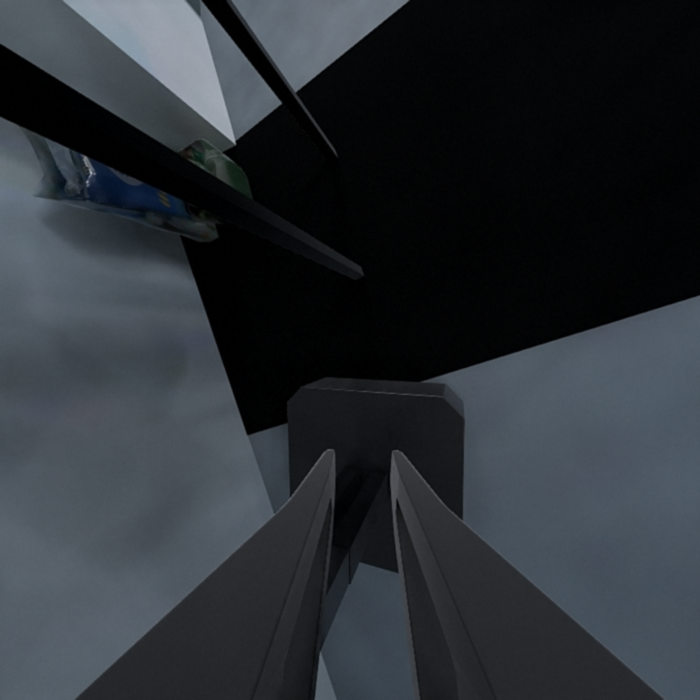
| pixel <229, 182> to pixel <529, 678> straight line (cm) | 139.1 |
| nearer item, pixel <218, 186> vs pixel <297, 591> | pixel <297, 591> |
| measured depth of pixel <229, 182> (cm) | 113.2 |
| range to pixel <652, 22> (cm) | 81.2 |
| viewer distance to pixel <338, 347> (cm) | 122.2 |
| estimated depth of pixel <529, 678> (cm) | 3.2 |
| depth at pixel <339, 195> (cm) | 117.0 |
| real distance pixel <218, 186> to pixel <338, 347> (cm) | 81.7 |
